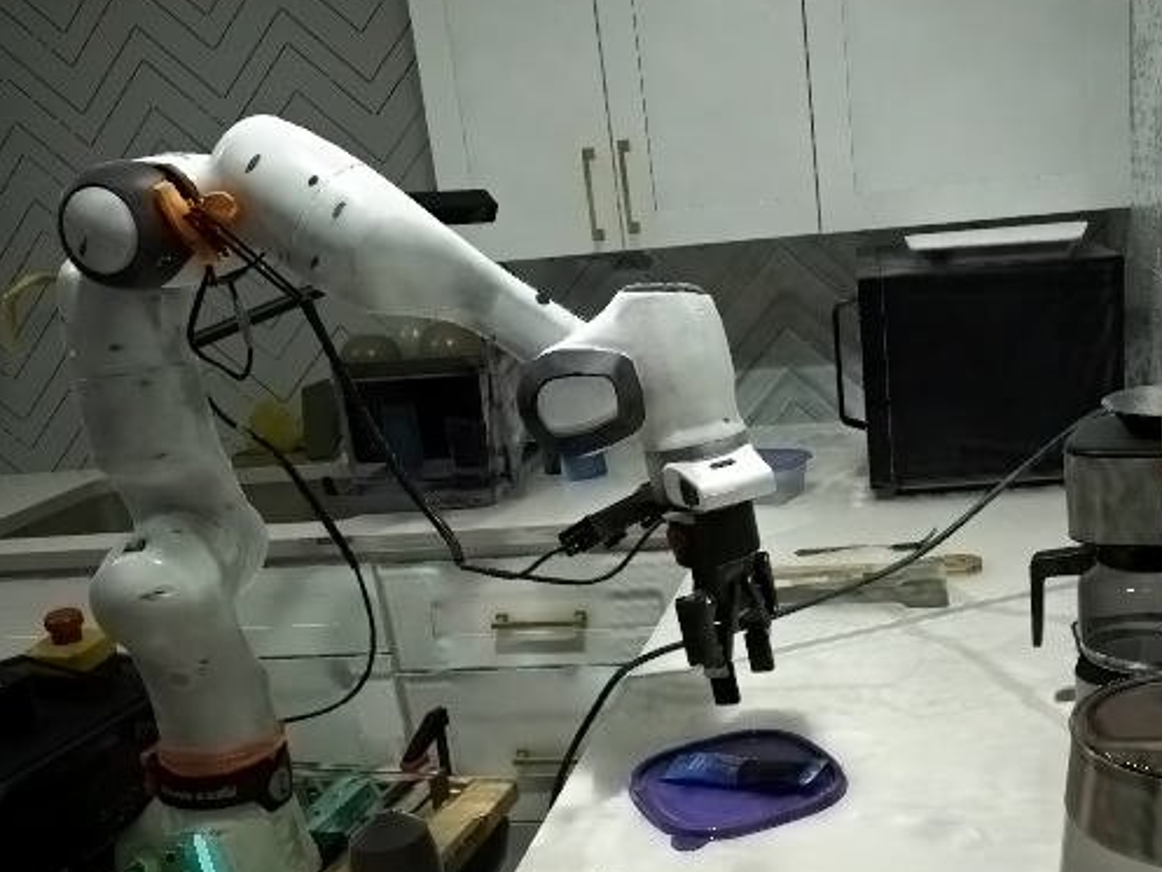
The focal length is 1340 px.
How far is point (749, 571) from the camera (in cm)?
116.7
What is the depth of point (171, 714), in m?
1.267
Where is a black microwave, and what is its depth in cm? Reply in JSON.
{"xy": [955, 330], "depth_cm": 188.4}
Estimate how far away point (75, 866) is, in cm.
132.8
